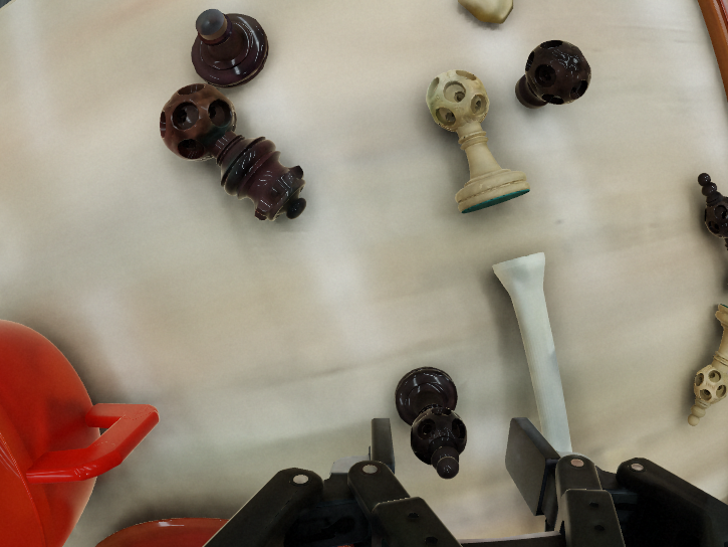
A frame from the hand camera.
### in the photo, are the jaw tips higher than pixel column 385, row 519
yes

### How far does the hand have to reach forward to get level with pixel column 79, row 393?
2 centimetres

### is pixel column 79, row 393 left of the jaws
yes

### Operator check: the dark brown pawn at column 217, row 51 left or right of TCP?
left

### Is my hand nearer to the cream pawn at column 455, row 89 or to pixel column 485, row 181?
pixel column 485, row 181

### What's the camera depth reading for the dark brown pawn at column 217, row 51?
15 centimetres

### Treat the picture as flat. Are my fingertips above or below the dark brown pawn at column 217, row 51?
below

